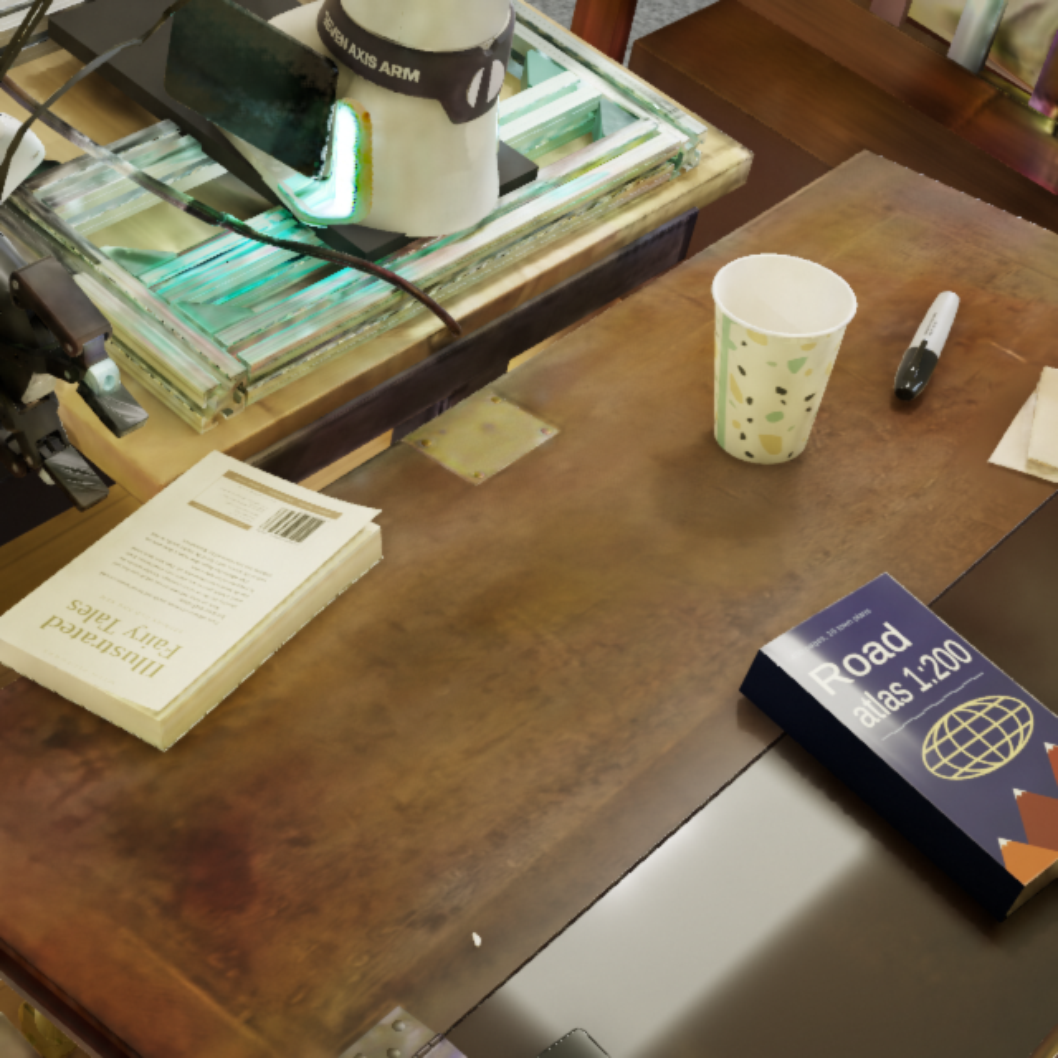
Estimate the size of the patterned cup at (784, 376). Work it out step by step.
Real size ≈ 13.0 cm
Opposite edges: (784, 254), (784, 461)
Size in pixels = 461 − 254 = 207 px
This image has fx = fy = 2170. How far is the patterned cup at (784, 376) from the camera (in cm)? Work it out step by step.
Distance from the camera = focal length × real size ÷ size in pixels = 2170 × 13.0 ÷ 207 = 136.3 cm
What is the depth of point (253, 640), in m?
1.190
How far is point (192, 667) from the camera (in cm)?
115.9
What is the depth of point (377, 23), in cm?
137.7
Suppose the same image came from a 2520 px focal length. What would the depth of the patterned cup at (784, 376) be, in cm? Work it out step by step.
Distance from the camera = focal length × real size ÷ size in pixels = 2520 × 13.0 ÷ 207 = 158.3 cm
